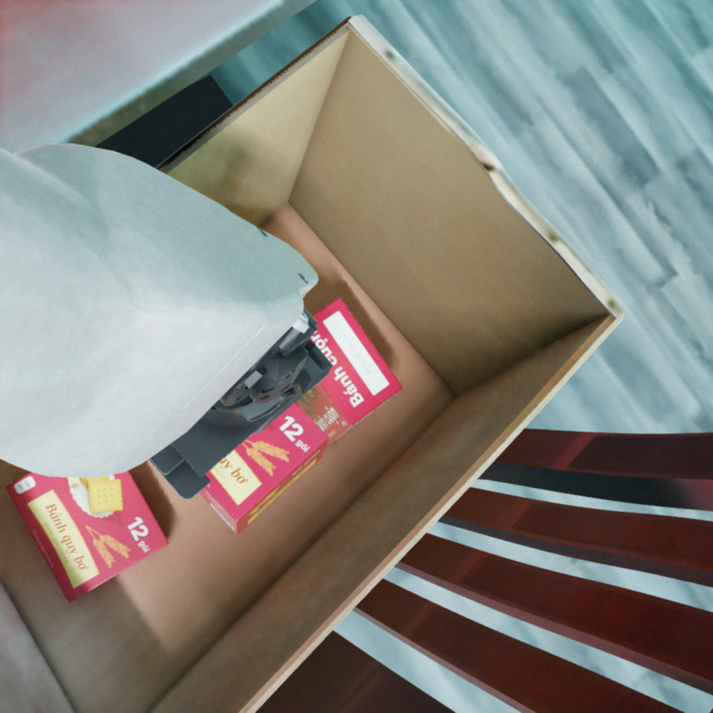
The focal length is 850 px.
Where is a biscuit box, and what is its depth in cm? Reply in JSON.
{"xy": [83, 530], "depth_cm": 70.1}
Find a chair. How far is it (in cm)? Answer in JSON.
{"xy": [555, 608], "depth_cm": 46.4}
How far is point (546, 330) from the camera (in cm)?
65.3
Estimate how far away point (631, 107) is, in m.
1.624
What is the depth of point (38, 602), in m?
0.738
